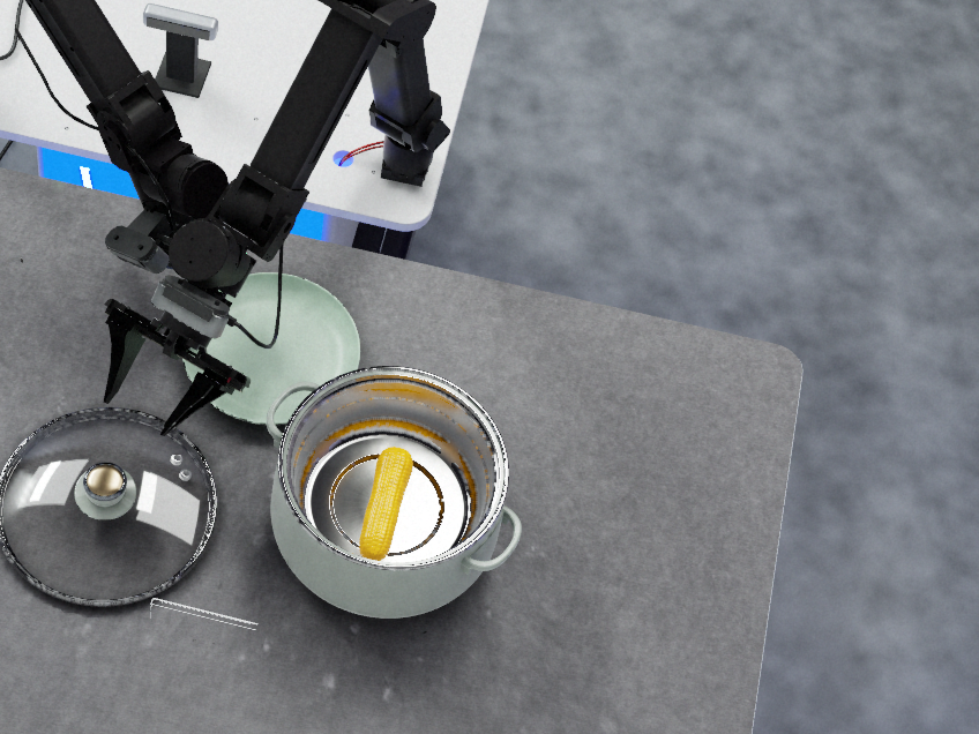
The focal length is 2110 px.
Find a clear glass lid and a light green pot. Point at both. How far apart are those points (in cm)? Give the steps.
Clear glass lid: at (114, 492), depth ≈ 220.0 cm
Light green pot: at (395, 410), depth ≈ 226.7 cm
Gap in the image plane ≈ 30.3 cm
Depth gap = 226.7 - 220.0 = 6.7 cm
Total distance = √(gap in the image plane² + depth gap²) = √(30.3² + 6.7²) = 31.0 cm
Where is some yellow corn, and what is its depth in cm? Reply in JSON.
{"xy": [387, 512], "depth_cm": 218.9}
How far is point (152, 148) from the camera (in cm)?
227.0
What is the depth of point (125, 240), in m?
2.280
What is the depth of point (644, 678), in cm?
219.7
